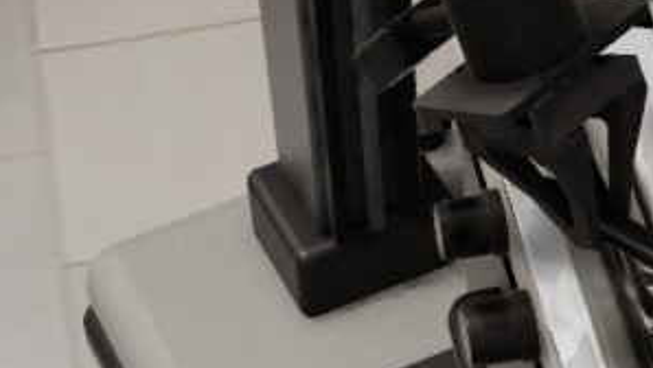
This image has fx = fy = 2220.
point column 616, row 101 camera range	1.00 m
point column 421, row 213 range from camera	2.00 m
camera depth of point column 548, row 62	0.98 m
point column 351, row 281 camera range	2.01 m
camera depth of point column 299, row 263	1.98 m
sensor-to-point column 25, row 66 distance	2.57 m
line length point column 299, row 263 to point column 25, row 66	0.70 m
